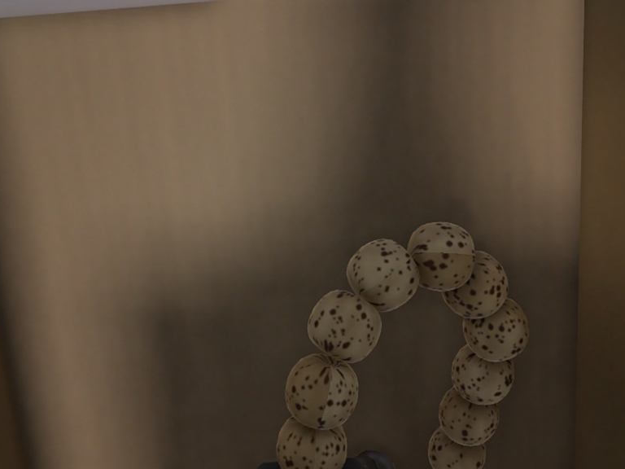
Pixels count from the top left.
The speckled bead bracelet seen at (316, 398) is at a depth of 9.2 centimetres.
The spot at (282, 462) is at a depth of 9.7 centimetres.
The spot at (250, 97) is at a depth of 13.0 centimetres.
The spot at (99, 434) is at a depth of 14.6 centimetres.
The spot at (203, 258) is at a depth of 13.7 centimetres.
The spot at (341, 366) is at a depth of 9.6 centimetres.
